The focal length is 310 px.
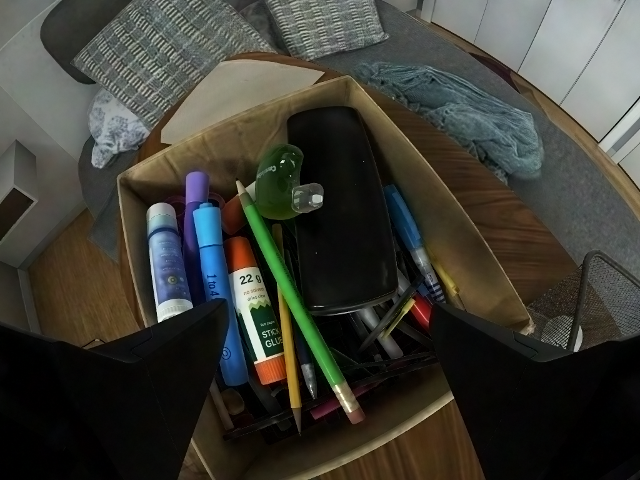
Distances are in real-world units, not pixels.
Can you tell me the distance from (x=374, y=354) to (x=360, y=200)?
0.353 feet

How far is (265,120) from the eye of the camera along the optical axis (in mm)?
224

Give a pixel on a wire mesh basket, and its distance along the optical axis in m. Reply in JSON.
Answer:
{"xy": [624, 272], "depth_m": 0.151}

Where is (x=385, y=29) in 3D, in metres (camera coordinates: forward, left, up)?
(1.097, -0.283, 0.906)

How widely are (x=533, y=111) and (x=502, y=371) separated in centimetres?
120.8

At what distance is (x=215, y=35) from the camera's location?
0.70 m

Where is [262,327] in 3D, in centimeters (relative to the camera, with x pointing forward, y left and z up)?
(17.9, 3.4, -5.3)

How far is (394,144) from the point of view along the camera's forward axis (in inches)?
8.43

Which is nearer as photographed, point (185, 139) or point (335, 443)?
point (335, 443)

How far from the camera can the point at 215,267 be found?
0.18 meters

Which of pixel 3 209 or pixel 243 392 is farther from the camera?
pixel 3 209

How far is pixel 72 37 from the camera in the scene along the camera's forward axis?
0.61m

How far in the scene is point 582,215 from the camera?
0.74m

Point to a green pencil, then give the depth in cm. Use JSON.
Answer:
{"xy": [330, 370], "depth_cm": 16.4}

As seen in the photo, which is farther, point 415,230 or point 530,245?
point 530,245

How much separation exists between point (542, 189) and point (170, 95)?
1.13 metres

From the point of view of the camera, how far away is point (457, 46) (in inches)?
43.39

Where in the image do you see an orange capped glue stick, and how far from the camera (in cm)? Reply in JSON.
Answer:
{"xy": [249, 304], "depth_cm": 18.3}

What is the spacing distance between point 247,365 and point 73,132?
141.1 cm

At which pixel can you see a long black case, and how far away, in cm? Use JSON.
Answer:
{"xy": [354, 250], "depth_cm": 18.3}

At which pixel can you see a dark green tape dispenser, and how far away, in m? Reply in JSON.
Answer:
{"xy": [277, 160], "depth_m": 0.187}

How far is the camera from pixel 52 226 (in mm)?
1305
